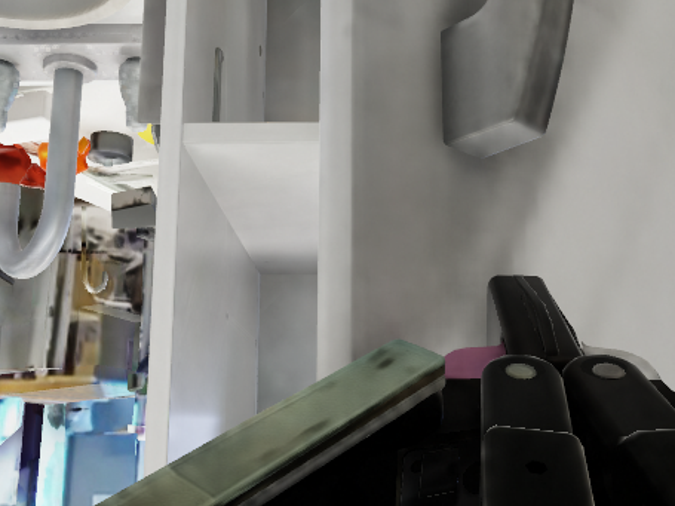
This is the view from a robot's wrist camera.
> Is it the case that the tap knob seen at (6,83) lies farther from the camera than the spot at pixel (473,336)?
Yes
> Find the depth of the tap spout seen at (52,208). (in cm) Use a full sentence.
The z-distance from the camera to the tap spout seen at (52,208) is 56.6 cm.
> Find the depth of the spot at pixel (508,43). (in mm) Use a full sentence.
Measured from the camera, the spot at pixel (508,43) is 168 mm away.
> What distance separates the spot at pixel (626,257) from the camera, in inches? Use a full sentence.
The z-distance from the camera to the spot at pixel (626,257) is 8.7 in.
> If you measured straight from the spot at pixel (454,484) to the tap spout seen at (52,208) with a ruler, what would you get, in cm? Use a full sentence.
The 3D distance between the spot at pixel (454,484) and the tap spout seen at (52,208) comes to 49.8 cm.
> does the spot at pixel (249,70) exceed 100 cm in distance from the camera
No
